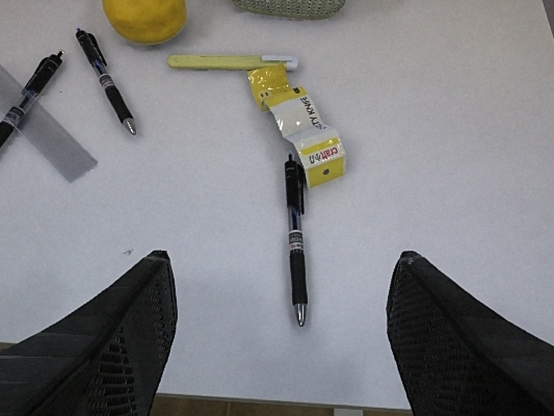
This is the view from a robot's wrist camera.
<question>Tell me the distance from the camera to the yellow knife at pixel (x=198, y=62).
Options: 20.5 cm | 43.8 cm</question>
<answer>43.8 cm</answer>
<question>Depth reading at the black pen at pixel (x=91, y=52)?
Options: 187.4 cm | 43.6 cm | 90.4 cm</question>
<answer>43.6 cm</answer>
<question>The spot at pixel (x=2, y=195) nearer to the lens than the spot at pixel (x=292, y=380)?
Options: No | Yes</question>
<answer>No</answer>
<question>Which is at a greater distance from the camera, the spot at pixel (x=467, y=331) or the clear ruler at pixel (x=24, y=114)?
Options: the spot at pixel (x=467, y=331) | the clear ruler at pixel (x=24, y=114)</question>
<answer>the clear ruler at pixel (x=24, y=114)</answer>
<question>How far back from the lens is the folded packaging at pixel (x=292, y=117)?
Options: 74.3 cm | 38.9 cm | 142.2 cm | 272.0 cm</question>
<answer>38.9 cm</answer>
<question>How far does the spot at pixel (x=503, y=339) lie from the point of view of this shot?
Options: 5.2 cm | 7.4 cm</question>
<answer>7.4 cm</answer>
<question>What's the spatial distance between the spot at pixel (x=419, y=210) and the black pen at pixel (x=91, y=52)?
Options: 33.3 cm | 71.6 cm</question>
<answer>33.3 cm</answer>
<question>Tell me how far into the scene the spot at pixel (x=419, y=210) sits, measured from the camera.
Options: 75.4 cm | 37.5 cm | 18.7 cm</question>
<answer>37.5 cm</answer>
